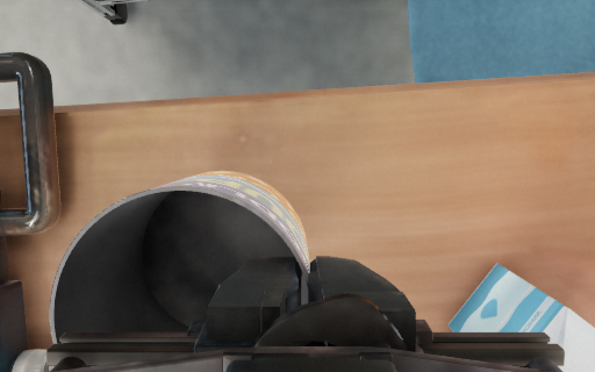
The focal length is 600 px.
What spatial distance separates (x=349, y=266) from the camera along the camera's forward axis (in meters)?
0.146

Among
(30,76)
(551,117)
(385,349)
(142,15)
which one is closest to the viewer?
(385,349)

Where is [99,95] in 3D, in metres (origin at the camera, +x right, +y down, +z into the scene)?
(-0.308, -0.140, 0.939)

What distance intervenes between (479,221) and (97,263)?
7.10 inches

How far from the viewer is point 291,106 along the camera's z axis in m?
0.278

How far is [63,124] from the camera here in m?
0.278

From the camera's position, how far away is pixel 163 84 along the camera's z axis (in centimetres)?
93.7

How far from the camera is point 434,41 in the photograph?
1.528 feet

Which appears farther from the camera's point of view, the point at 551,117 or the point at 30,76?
the point at 551,117

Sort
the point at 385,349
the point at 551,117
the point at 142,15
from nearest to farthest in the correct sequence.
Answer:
the point at 385,349
the point at 551,117
the point at 142,15

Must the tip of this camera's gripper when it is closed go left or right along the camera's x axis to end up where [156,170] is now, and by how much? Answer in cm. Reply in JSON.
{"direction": "left", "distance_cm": 6.7}

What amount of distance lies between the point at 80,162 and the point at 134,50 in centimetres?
70.0

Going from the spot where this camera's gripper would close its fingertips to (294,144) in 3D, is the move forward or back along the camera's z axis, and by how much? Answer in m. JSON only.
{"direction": "forward", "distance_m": 0.120}

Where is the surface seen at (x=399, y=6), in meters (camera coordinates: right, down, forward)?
(0.156, -0.276, 0.929)

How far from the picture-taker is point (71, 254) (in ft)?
0.467

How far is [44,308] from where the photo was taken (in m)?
0.285

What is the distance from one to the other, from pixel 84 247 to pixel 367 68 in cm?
82.6

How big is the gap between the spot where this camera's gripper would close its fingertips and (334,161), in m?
0.128

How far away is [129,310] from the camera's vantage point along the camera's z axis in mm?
194

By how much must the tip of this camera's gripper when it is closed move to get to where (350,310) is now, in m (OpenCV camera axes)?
(0.008, -0.008, -0.053)

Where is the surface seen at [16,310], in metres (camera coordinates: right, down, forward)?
(-0.126, 0.056, 0.272)

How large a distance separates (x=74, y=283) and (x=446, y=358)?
9.8 cm

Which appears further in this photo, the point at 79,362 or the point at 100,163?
the point at 100,163

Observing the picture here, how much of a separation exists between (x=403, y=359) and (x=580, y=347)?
12.8 centimetres

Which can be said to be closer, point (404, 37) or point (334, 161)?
point (334, 161)

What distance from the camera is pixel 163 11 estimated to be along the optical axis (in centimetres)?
92.9

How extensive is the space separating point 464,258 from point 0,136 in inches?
8.77
